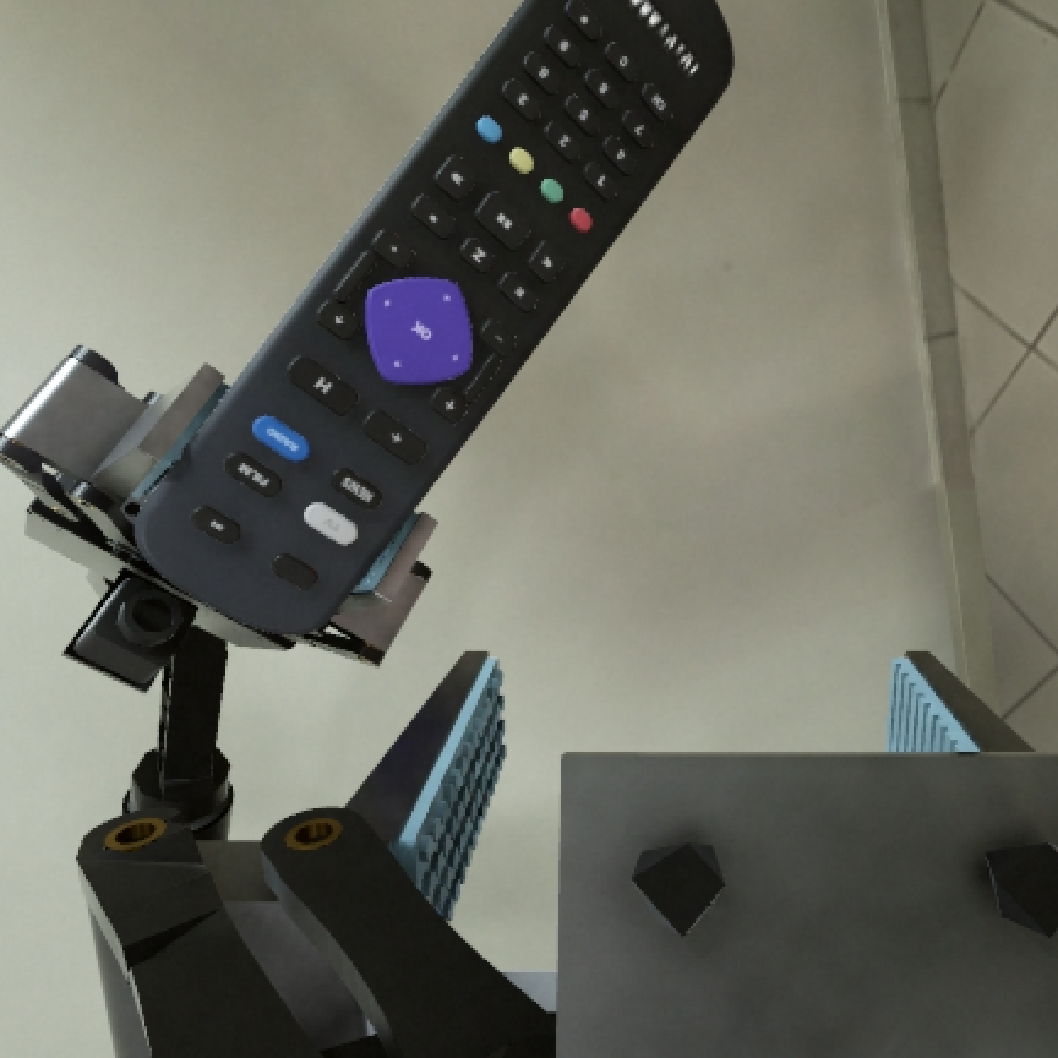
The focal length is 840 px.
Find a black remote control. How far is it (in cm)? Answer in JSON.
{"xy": [373, 317], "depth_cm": 18.8}
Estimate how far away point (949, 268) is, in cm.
124.2
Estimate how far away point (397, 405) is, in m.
0.195
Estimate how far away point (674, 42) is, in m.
0.217
